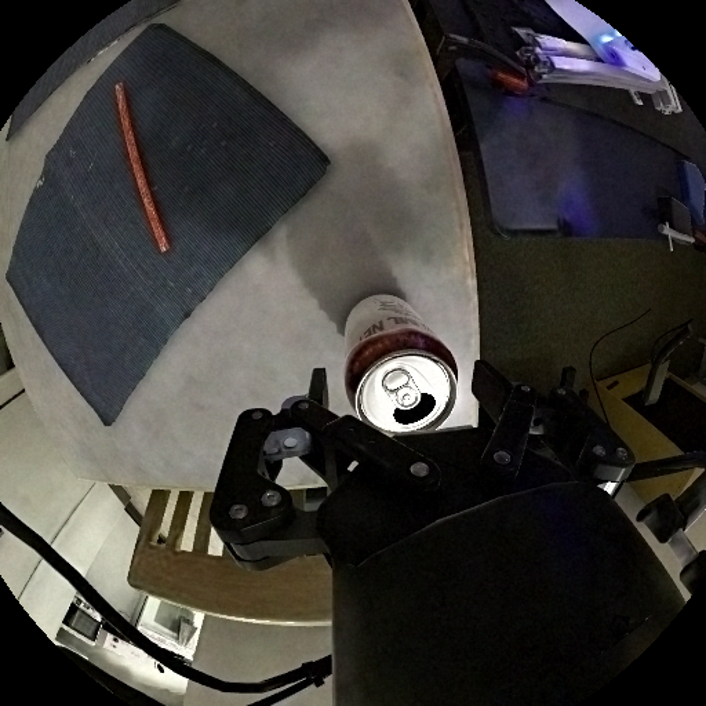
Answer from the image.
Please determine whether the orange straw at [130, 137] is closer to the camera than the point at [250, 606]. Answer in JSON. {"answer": true}
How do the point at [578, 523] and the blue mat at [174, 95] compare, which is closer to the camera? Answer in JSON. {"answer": "point at [578, 523]"}
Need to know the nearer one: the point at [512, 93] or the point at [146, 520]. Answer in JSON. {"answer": "point at [512, 93]"}
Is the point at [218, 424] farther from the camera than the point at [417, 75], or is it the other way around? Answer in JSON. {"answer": "point at [218, 424]"}
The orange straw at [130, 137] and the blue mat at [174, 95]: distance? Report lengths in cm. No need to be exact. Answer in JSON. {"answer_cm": 6}
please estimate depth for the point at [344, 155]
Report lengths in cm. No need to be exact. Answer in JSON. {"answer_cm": 20}
